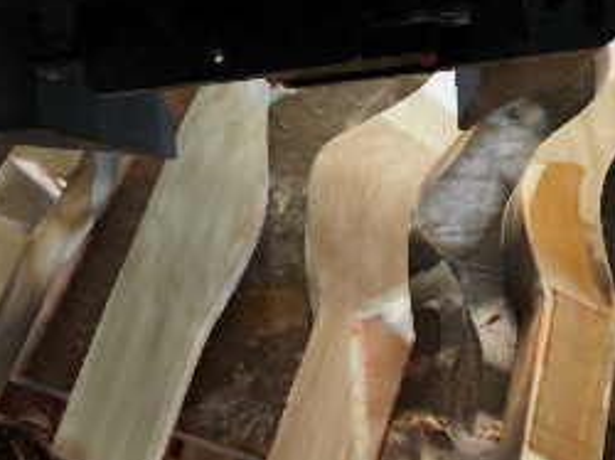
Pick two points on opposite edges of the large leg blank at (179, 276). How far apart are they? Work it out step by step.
Actual size ≈ 6.9 cm
Edge pixels: (128, 255), (228, 296)
Size in the image = √((228 - 128)² + (296 - 255)²) = 108 px
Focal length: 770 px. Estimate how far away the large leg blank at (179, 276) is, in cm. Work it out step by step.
Depth = focal length · actual size / size in the image = 770 · 6.9 / 108 = 49.2 cm
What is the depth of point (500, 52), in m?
0.13
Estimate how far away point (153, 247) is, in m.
0.47
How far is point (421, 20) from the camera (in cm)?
13.0
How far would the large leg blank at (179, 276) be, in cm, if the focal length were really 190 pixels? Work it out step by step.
Depth = focal length · actual size / size in the image = 190 · 6.9 / 108 = 12.1 cm
